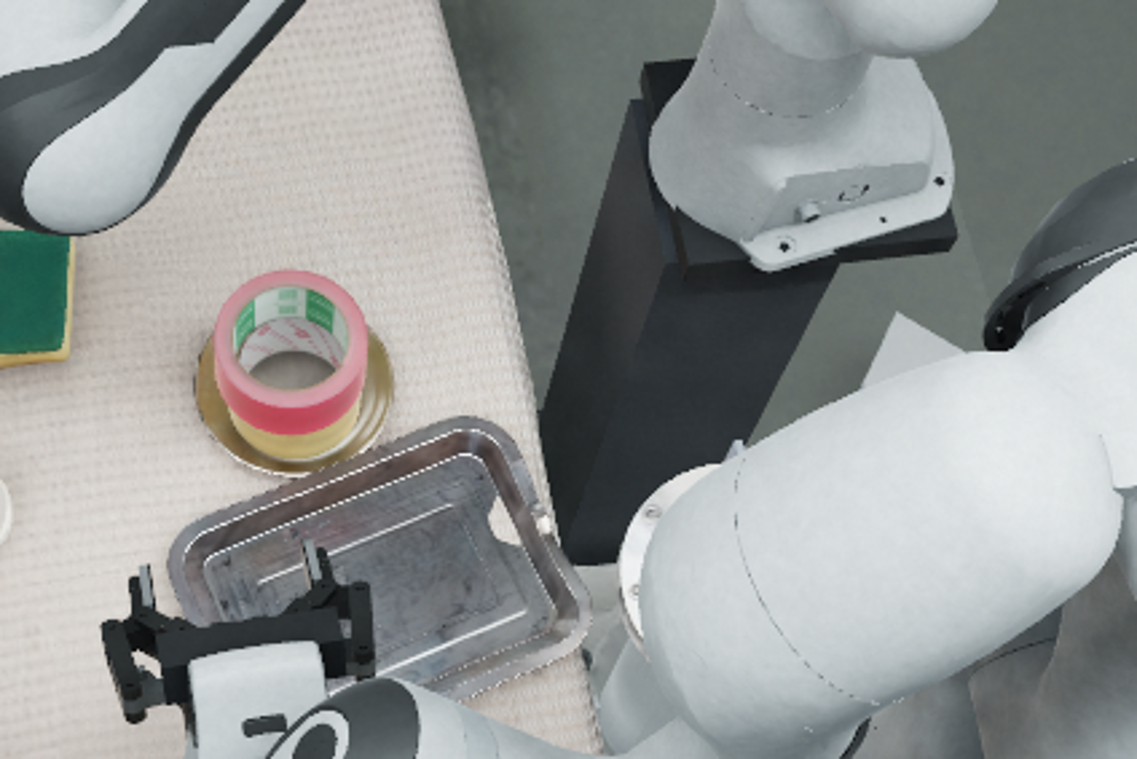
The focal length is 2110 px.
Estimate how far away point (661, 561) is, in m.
0.79
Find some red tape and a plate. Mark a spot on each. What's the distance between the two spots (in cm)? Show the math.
Red tape: pixel (264, 293), depth ≈ 139.4 cm
Plate: pixel (218, 411), depth ≈ 146.4 cm
Difference across the image ≈ 8.2 cm
Depth difference = 146.4 - 139.4 = 7.0 cm
Straight-line distance = √(difference across the image² + depth difference²) = √(8.2² + 7.0²) = 10.8 cm
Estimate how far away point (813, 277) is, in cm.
159.7
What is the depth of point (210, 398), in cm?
146.5
